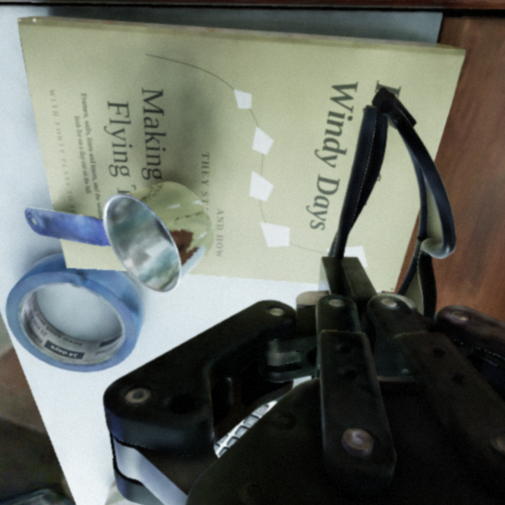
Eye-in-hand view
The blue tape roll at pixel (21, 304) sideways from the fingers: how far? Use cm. left 20.0
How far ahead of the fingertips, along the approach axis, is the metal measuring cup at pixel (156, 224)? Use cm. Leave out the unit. 7.6
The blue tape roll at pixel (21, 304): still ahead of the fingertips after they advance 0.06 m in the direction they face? yes
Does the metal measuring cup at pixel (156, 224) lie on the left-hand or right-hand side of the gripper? left
